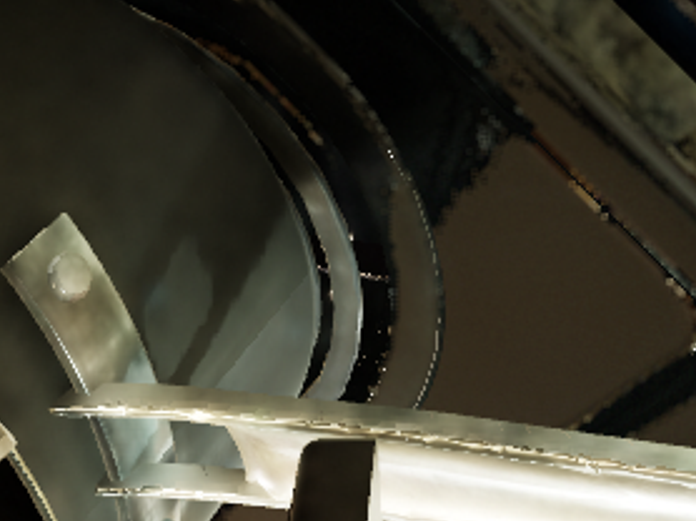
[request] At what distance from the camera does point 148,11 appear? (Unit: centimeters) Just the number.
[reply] 39.0
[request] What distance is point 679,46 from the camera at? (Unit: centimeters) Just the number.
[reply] 34.0
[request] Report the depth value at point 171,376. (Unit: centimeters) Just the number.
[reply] 30.7
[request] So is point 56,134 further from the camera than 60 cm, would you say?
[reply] No.
